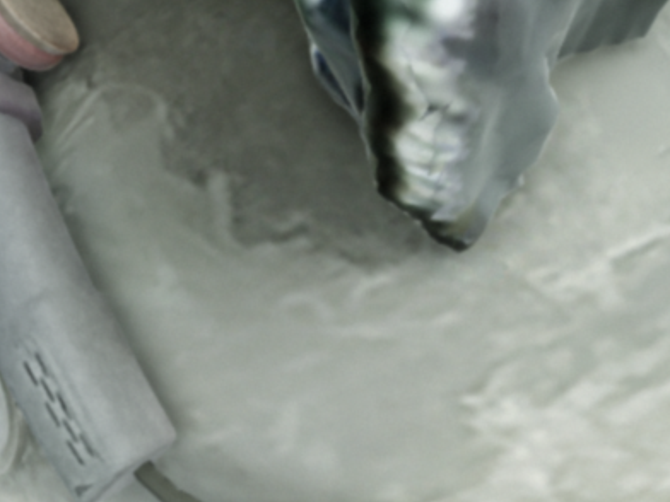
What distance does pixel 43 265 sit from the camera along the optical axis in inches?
7.82

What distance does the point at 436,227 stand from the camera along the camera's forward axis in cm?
17.2

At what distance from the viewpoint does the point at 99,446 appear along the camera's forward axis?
179 mm

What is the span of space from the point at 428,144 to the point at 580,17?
0.085 meters

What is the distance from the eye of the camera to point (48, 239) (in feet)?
0.684

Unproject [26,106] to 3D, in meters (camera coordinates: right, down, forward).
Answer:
(-0.171, -0.074, 0.233)

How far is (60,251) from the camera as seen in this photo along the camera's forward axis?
8.35 inches

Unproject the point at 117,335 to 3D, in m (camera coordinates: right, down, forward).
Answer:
(-0.101, 0.042, 0.219)

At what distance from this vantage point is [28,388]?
7.29 inches

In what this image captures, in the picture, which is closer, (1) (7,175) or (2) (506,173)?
(2) (506,173)

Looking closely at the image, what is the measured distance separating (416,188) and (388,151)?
1.9 cm

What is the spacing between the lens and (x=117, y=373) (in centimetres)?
20.3

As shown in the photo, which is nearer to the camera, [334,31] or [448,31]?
[448,31]

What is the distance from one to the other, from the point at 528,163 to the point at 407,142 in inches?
2.68

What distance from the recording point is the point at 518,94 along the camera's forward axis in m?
0.140

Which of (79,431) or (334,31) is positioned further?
(79,431)

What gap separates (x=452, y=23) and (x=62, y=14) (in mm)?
260
